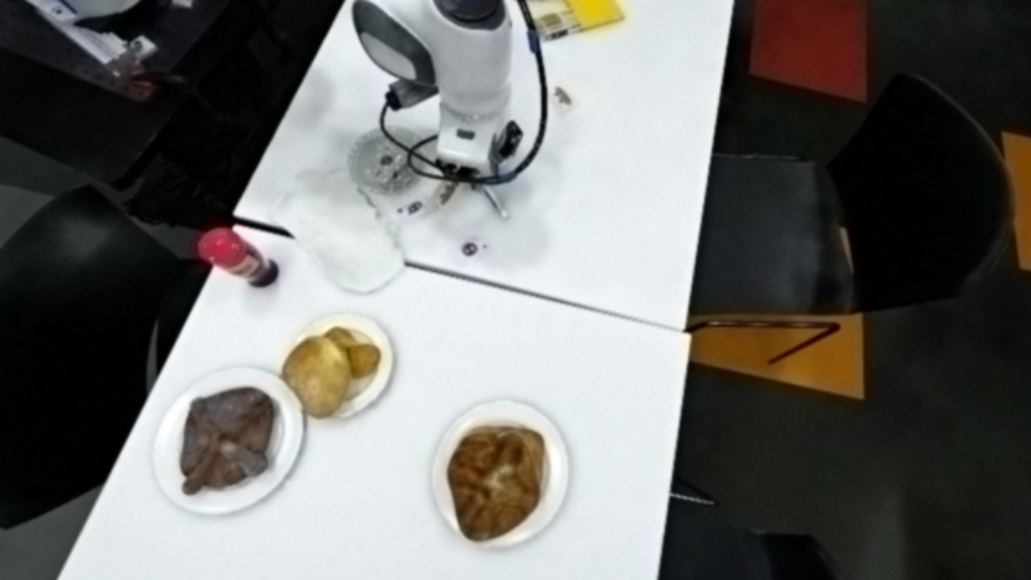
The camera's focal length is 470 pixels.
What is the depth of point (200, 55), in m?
0.832
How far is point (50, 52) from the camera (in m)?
0.789
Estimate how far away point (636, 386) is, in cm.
72.1
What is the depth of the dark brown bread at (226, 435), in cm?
60.2
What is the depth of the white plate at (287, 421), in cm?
66.8
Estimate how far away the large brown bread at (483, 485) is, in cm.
57.7
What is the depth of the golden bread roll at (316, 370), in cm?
62.9
